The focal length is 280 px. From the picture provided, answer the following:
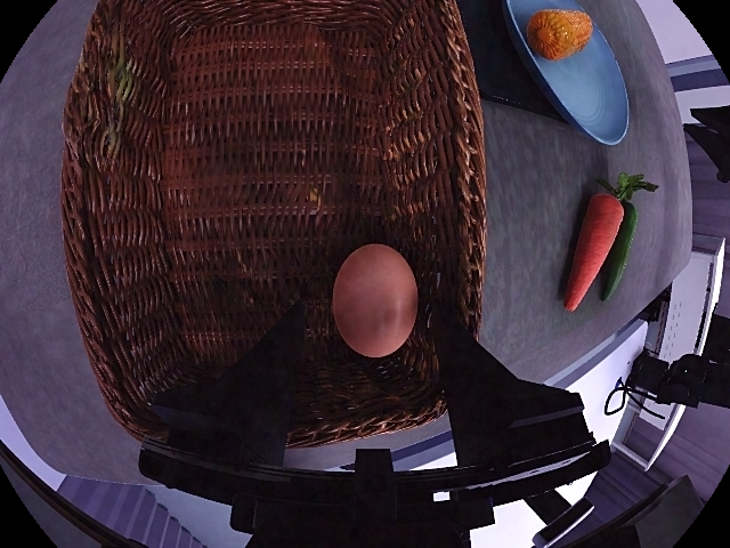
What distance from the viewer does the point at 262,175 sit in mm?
145

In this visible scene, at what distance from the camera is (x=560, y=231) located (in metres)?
0.224

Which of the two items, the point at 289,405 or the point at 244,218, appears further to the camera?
the point at 244,218

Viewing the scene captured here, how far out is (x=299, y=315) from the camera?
0.129 m

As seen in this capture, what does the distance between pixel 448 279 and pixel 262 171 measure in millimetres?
116

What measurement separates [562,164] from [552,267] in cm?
10.1

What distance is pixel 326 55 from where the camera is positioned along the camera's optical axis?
13.8cm

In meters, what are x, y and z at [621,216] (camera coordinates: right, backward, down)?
(0.250, -0.193, -0.056)

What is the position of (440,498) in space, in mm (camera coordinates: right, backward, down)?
(86, -244, 255)

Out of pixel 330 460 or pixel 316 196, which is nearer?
pixel 316 196

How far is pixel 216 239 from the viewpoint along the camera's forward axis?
0.143 m

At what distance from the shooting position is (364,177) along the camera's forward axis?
160mm

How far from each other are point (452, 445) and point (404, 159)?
0.260m

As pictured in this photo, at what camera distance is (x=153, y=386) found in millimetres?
121

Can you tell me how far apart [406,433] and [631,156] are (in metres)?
0.455

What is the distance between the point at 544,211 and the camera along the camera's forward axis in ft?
0.704

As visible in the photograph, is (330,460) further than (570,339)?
No
